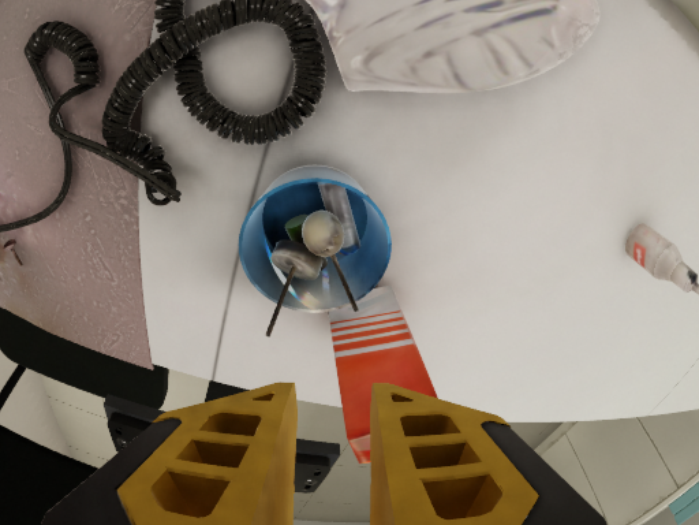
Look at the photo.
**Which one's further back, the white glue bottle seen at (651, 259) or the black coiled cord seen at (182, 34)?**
The white glue bottle is more distant.

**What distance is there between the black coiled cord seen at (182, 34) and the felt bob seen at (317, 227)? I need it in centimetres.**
Somewhere around 9.5 cm.

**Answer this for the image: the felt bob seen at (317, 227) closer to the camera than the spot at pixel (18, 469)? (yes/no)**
Yes.

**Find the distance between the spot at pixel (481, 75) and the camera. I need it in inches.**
Maybe 4.8 in.

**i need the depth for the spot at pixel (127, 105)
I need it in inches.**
That's 4.4 in.

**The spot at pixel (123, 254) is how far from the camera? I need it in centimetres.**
17.1 cm or so.

